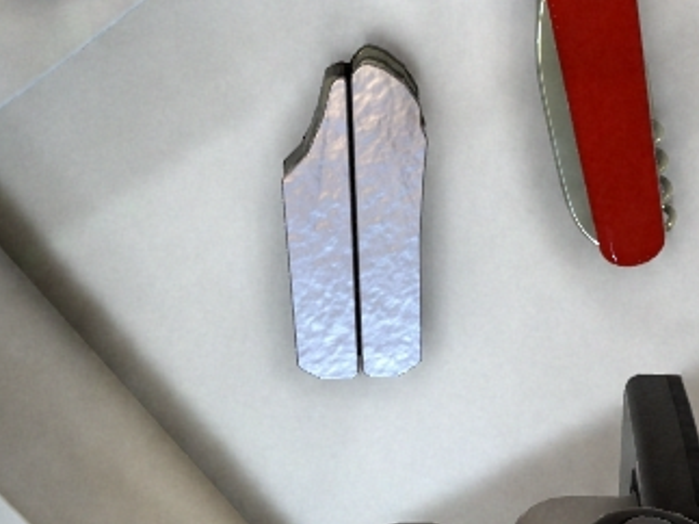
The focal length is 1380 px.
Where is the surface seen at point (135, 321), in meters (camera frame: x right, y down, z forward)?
(-0.055, 0.016, 0.364)

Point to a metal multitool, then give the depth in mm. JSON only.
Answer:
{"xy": [349, 245], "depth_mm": 340}

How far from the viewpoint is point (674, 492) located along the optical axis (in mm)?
131

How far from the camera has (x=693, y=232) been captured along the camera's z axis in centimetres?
35.3

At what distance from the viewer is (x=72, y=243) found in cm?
35.3

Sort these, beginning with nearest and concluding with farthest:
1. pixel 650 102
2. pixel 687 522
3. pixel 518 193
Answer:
pixel 687 522 < pixel 650 102 < pixel 518 193

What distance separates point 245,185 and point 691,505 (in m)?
0.229

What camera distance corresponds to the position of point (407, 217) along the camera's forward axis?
0.336 meters

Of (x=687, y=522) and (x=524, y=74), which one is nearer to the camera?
(x=687, y=522)

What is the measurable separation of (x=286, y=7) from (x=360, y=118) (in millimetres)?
30

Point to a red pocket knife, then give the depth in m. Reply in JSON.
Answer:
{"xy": [591, 152], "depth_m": 0.325}

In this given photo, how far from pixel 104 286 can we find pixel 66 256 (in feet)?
0.041

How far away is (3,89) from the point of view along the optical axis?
24.0 cm

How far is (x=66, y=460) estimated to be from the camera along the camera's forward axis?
32.8cm

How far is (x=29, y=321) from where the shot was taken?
1.138 ft

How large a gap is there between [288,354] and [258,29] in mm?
89

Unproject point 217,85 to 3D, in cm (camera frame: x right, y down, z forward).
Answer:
(-3.1, -4.2, 33.3)

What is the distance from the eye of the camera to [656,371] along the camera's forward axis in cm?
37.3

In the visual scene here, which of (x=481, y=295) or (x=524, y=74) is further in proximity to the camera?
(x=481, y=295)
